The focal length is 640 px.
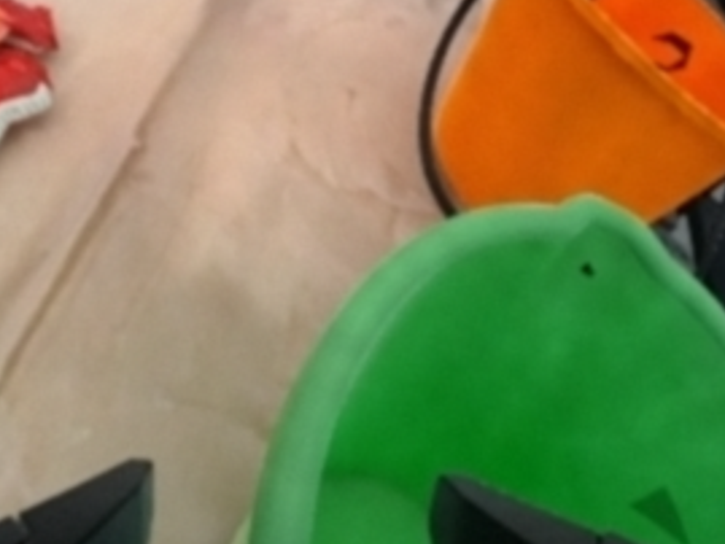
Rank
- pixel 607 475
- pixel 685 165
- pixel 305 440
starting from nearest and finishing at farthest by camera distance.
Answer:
pixel 305 440
pixel 607 475
pixel 685 165

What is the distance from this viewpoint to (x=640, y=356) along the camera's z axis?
0.177 m

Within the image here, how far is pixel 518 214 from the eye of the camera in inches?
5.48

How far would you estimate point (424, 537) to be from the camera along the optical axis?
247 millimetres

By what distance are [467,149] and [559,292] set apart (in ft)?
0.575

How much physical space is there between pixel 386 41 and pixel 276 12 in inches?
3.04

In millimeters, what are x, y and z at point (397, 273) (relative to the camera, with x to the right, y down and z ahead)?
(6, 0, 115)

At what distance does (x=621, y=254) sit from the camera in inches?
6.51

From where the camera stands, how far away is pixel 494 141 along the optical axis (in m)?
0.314

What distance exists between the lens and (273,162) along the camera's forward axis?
1.007 ft

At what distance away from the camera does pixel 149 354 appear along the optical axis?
0.232m

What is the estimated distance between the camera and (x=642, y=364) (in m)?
0.178

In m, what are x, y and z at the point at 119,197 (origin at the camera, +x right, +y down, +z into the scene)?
(-0.104, -0.032, 0.259)

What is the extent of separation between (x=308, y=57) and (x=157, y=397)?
22.4cm

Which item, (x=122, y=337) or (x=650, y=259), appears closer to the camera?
(x=650, y=259)

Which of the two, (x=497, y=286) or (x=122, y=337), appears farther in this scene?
(x=122, y=337)

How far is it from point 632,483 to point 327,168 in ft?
0.681

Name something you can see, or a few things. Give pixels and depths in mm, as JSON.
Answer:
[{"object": "orange halloween bucket", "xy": [588, 25], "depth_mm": 243}]
